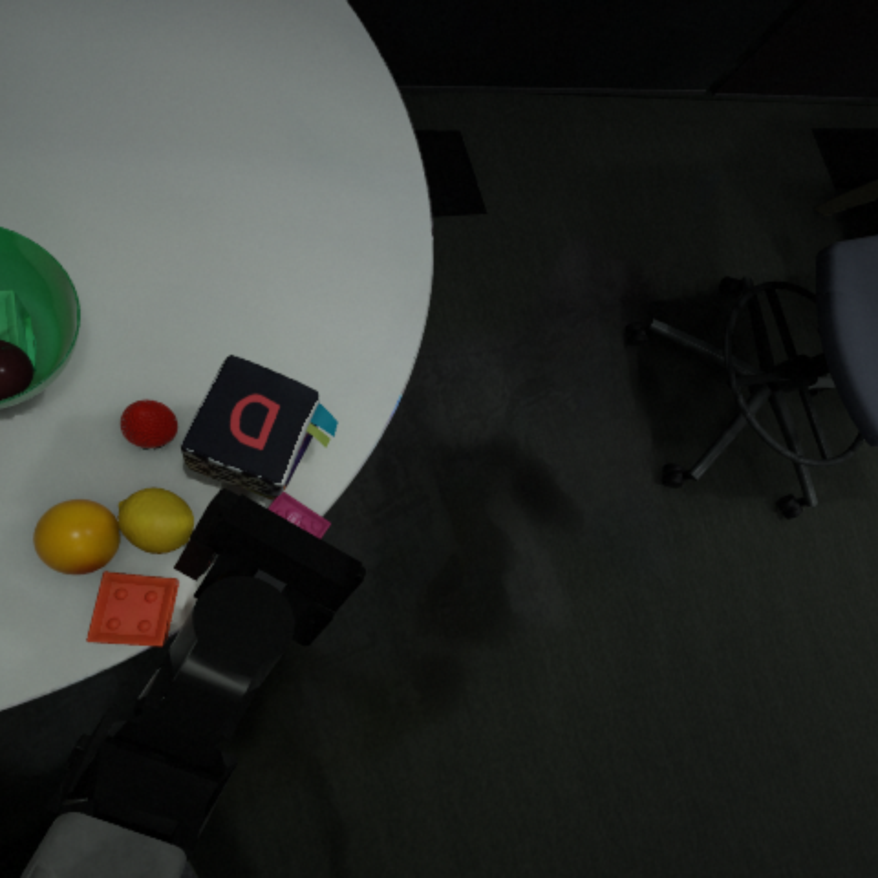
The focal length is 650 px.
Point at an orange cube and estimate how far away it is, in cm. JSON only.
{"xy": [132, 597], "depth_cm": 51.9}
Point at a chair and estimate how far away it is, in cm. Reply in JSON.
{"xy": [871, 379], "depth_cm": 127.9}
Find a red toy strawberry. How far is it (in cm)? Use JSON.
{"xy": [154, 427], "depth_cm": 56.2}
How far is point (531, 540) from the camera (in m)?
1.541
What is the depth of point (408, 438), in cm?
147.7
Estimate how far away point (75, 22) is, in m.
0.656
